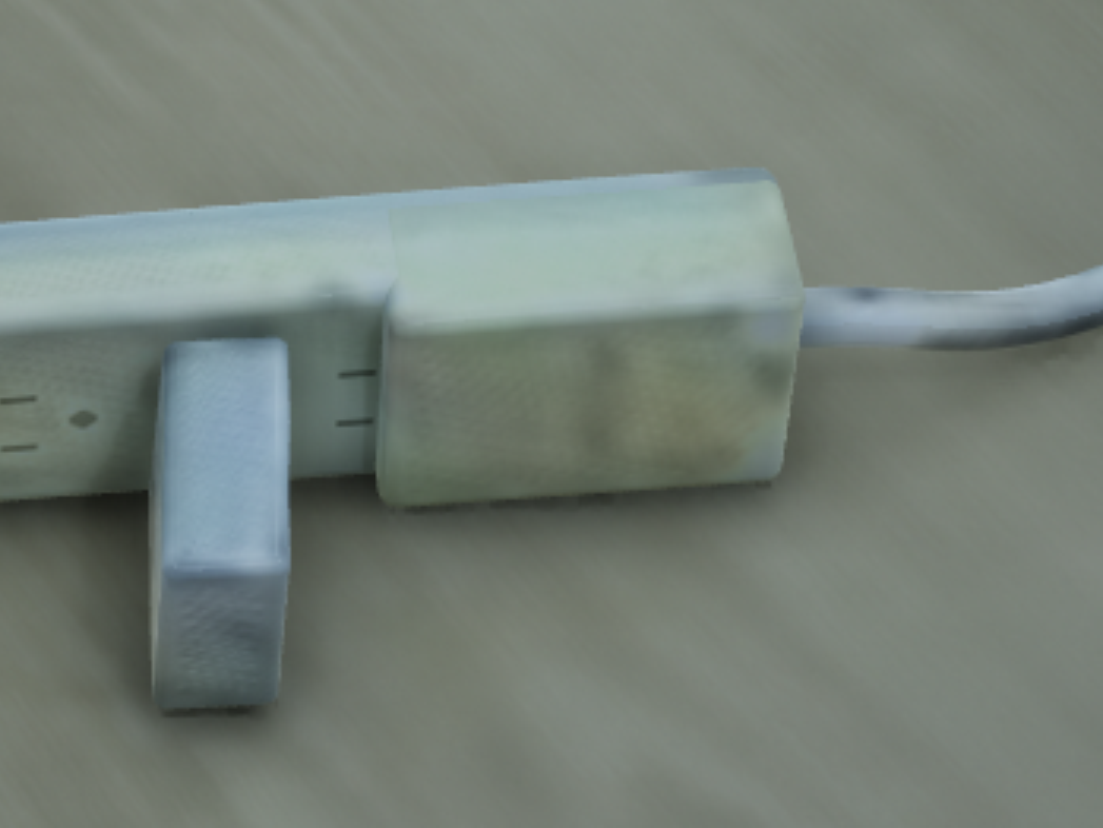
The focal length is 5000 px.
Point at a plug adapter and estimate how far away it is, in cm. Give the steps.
Location: (207, 421)
Edge pixels: (219, 341), (219, 707)
Span in pixels = 707 - 341 = 366 px
True span ≈ 6.2 cm
Distance from the camera = focal length · true span / span in pixels = 5000 · 6.2 / 366 = 84.7 cm
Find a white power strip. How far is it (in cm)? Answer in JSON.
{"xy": [463, 352], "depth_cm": 84.4}
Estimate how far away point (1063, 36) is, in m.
0.95
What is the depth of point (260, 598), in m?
0.82
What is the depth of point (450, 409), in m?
0.85
